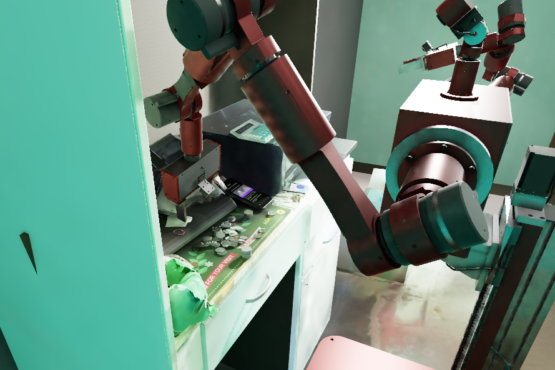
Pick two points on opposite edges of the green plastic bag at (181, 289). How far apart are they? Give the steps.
Actual size ≈ 13.6 cm
Edges: (168, 260), (197, 322)
Size in the image = √((197 - 168)² + (322 - 260)²) = 68 px
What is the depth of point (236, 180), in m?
1.298
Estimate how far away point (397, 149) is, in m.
0.728
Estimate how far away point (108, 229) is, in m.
0.667
